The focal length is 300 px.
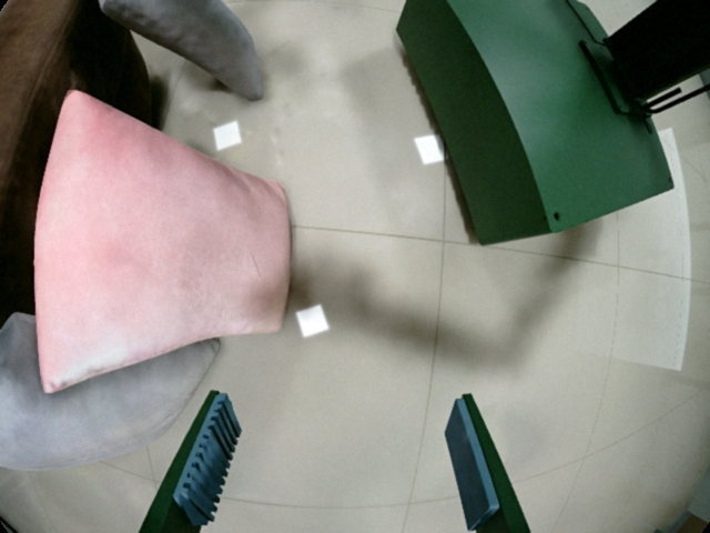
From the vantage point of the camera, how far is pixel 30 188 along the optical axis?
0.18 m

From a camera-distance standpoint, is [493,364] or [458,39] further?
[493,364]

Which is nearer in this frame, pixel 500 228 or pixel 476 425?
pixel 476 425

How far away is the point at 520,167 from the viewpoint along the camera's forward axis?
1.134 feet

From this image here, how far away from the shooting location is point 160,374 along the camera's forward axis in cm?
33.7

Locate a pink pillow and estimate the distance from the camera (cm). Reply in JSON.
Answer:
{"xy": [128, 257], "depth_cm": 21.3}

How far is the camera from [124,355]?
227 millimetres

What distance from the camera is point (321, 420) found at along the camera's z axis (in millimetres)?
521

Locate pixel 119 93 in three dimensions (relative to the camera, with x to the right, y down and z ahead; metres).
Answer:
(-0.364, -0.267, 0.310)

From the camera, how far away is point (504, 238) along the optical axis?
0.43 m

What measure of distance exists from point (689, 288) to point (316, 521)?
1.63 meters

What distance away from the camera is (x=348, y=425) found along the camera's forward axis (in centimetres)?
52.7

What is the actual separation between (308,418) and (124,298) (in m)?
0.42

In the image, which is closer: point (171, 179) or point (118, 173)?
point (118, 173)

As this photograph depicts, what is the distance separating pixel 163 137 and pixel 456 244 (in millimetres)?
516

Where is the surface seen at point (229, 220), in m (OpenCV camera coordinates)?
(-0.146, -0.054, 0.327)

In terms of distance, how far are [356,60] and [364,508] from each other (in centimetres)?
99.2

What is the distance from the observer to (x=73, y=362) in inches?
6.93
